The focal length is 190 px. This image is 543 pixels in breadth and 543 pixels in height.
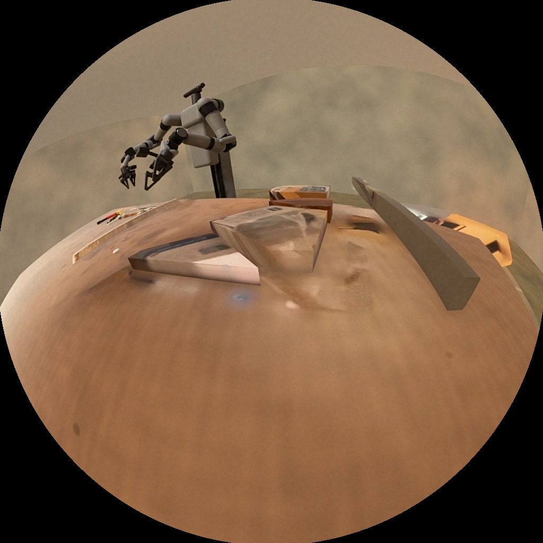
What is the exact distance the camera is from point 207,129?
0.825 meters

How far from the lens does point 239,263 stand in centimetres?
20.1

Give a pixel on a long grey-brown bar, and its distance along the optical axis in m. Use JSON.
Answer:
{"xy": [448, 265], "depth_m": 0.136}

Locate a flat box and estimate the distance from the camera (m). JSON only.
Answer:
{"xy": [222, 263], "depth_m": 0.205}

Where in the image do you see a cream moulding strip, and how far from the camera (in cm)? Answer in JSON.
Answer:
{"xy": [98, 242], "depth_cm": 42.4}

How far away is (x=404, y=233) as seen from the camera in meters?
0.243

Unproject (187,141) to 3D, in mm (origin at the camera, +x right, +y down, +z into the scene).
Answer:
(-336, -524, 583)

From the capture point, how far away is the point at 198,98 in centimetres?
72.5

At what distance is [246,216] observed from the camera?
0.312 metres

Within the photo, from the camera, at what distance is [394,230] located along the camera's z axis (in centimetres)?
28.3

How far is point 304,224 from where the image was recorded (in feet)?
0.855

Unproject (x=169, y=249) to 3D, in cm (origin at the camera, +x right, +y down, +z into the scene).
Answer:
(-15.3, -3.3, 25.5)

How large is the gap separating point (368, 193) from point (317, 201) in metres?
0.196

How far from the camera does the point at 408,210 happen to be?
257 mm

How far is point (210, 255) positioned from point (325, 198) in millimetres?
271

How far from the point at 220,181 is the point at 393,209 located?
1107 millimetres

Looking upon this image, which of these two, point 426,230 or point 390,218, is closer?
point 426,230

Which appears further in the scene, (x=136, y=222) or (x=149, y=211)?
(x=149, y=211)

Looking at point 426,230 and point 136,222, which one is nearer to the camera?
point 426,230

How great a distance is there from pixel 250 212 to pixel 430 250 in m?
0.291
